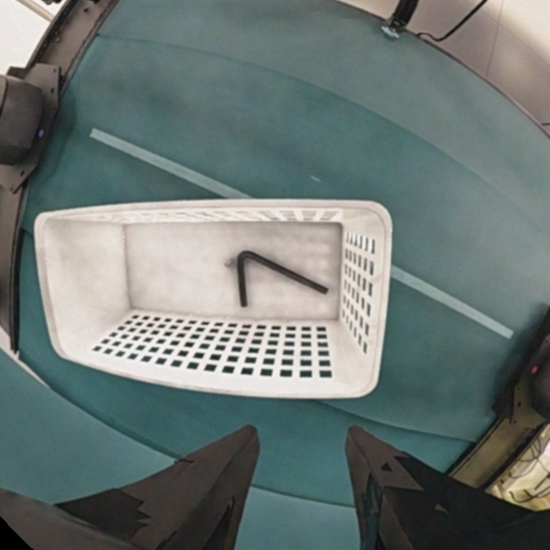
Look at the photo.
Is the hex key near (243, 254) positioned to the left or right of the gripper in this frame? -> Easy: left.
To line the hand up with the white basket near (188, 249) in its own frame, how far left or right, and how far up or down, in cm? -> The gripper should go 12.7 cm left and 7.7 cm up.
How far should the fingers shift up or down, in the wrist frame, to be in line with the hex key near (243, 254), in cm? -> Jog 7.0 cm up.
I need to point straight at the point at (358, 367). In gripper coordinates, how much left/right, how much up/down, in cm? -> In the gripper's frame, pointing the fingers straight at the point at (358, 367) calls for a shift of 4.4 cm right and 2.4 cm down.
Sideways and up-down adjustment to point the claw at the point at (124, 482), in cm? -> 25.9 cm left and 26.3 cm down, roughly.
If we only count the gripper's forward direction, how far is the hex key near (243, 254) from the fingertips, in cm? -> It's 20.7 cm.
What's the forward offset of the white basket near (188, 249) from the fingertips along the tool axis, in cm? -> About 21.5 cm along the axis.
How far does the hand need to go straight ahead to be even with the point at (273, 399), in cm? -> It's 25.9 cm.
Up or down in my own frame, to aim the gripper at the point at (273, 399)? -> For pointing at the point at (273, 399), the required vertical shift in the gripper's frame is down.
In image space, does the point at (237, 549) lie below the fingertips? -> Yes.
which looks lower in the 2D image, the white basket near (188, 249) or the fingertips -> The fingertips are lower in the 2D image.
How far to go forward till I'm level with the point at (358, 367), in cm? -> That'd be 13.6 cm.
